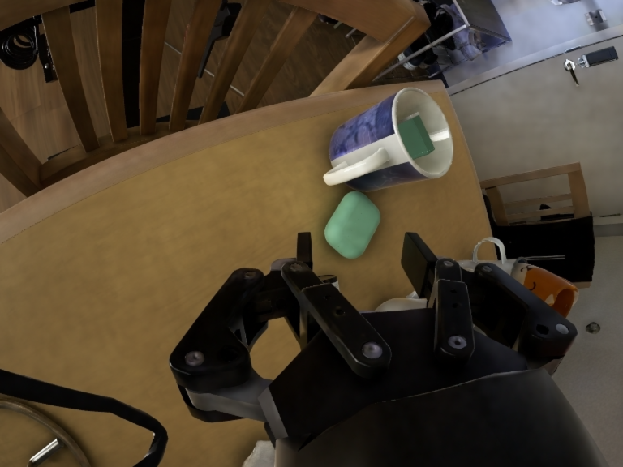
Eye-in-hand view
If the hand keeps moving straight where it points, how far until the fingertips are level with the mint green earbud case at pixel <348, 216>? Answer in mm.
89 mm
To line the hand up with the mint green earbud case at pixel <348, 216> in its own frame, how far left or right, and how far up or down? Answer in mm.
8 mm to the right and 16 mm down
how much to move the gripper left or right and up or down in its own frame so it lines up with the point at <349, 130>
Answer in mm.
9 mm to the right and 58 mm up
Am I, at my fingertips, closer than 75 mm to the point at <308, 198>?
No
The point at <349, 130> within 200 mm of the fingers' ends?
Yes
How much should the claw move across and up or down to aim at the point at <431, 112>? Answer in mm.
84 mm to the right and 80 mm up
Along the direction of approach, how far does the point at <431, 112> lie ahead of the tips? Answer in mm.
104 mm
